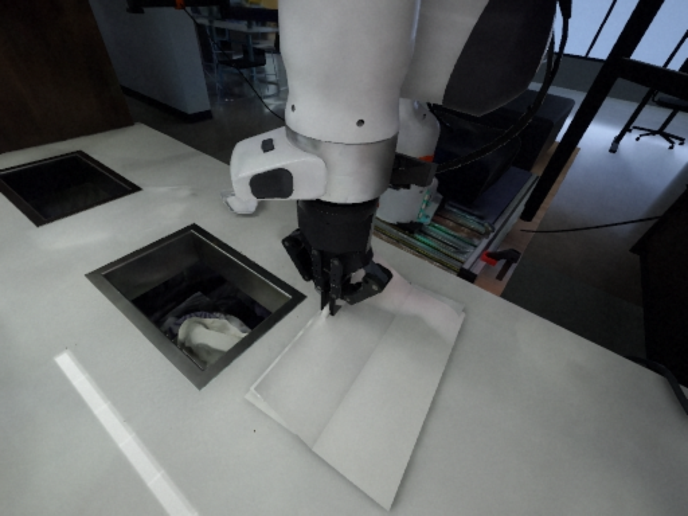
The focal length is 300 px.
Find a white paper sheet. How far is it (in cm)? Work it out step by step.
Pixel: (331, 386)
Endpoints: (312, 321), (427, 412)
Apparent size = √((427 − 312)² + (412 − 321)²) = 147 px
True size ≈ 17.0 cm
Depth = focal length × true size / apparent size = 300 × 17.0 / 147 = 34.7 cm
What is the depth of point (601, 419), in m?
0.364
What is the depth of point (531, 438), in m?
0.342
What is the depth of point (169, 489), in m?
0.283
